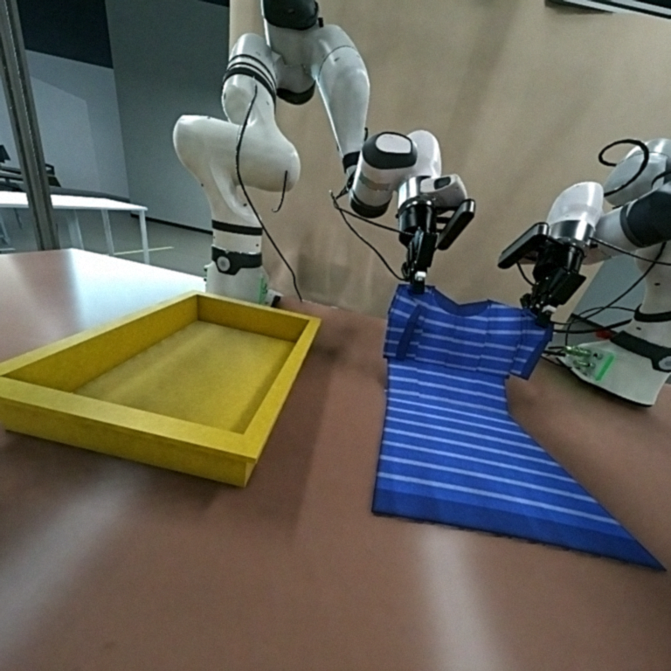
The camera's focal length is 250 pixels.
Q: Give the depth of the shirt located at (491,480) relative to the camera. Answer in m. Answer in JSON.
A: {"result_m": 0.341}
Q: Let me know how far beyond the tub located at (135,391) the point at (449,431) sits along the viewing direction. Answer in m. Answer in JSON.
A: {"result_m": 0.056}
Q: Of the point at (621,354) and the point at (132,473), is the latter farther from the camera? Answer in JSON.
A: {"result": false}
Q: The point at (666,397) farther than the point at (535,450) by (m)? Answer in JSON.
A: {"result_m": 0.324}
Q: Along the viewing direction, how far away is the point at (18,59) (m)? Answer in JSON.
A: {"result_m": 0.685}
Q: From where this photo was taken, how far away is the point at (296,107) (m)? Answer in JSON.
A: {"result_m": 1.191}
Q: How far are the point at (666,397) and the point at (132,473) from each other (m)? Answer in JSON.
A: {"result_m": 1.258}
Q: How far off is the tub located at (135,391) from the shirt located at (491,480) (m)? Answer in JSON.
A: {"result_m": 0.502}
